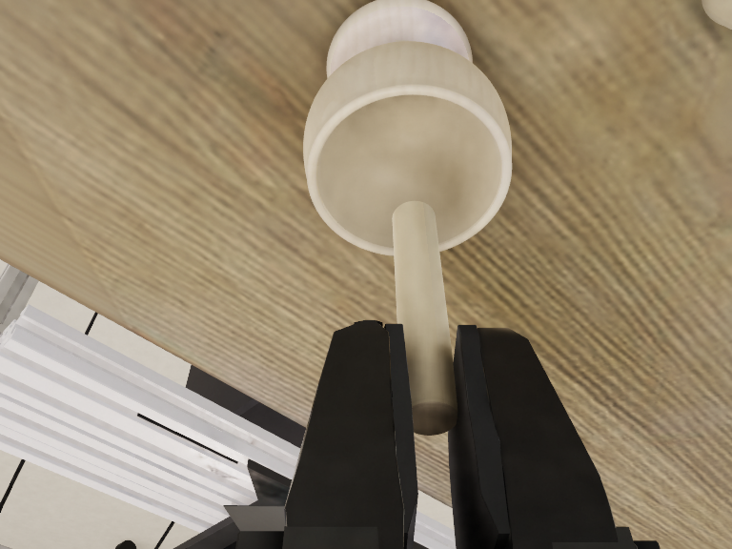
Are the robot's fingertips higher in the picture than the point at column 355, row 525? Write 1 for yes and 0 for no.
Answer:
1
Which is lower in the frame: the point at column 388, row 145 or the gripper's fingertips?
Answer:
the gripper's fingertips
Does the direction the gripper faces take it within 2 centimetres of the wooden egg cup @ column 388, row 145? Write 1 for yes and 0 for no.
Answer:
1
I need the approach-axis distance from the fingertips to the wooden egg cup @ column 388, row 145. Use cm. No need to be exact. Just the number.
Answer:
8
